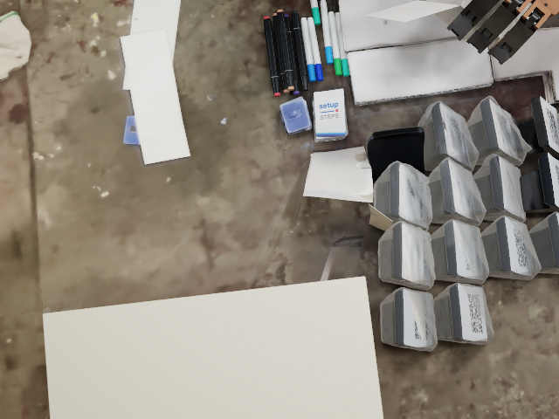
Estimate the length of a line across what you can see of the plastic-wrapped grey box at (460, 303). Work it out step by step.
Actual size ≈ 10.1 cm
Edge pixels: (458, 282), (466, 342)
Size in pixels = √((466 - 458)² + (342 - 282)²) = 61 px
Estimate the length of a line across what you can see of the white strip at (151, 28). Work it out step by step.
Actual size ≈ 8.7 cm
Edge pixels: (131, 26), (176, 32)
Size in pixels = √((176 - 131)² + (32 - 26)²) = 45 px
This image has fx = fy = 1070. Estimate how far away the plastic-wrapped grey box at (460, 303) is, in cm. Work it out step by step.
Distance from the camera = focal length × actual size / size in pixels = 1070 × 10.1 / 61 = 177.2 cm
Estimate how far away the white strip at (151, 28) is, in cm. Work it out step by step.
Distance from the camera = focal length × actual size / size in pixels = 1070 × 8.7 / 45 = 206.9 cm
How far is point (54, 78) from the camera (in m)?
2.019
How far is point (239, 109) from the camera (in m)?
2.005
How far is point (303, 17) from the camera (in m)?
2.024
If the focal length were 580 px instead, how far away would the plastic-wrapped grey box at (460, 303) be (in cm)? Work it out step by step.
Distance from the camera = focal length × actual size / size in pixels = 580 × 10.1 / 61 = 96.0 cm
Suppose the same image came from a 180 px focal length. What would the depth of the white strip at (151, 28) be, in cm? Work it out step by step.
Distance from the camera = focal length × actual size / size in pixels = 180 × 8.7 / 45 = 34.8 cm
